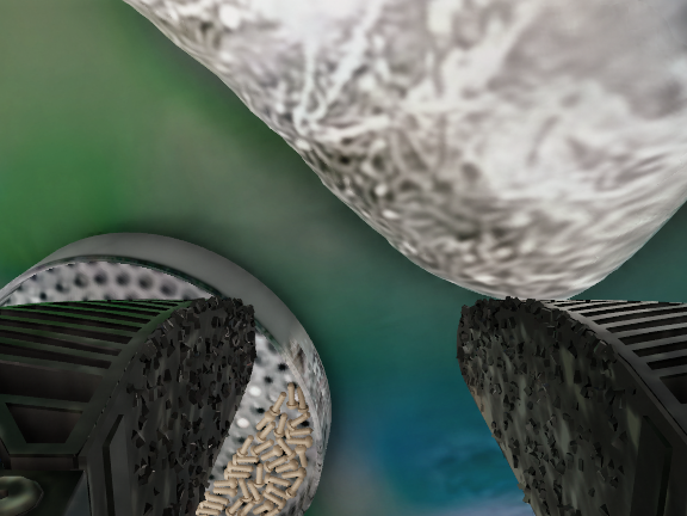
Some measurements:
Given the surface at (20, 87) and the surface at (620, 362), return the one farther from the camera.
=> the surface at (20, 87)
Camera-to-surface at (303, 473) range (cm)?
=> about 25.5cm
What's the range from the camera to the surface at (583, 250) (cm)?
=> about 19.5cm
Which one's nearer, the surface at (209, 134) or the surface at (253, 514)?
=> the surface at (209, 134)
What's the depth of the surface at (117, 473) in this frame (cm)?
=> about 6.7cm
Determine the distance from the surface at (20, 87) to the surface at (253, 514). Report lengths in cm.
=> about 14.6cm
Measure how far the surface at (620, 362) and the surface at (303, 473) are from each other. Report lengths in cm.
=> about 19.1cm
